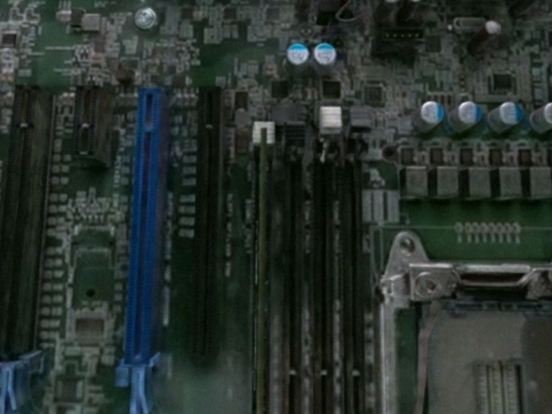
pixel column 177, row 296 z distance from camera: 14.0 centimetres.
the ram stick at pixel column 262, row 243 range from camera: 10.9 centimetres.
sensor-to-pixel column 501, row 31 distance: 15.1 centimetres.
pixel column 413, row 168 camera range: 13.9 centimetres.
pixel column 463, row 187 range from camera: 14.3 centimetres.
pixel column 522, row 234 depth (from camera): 14.4 centimetres.
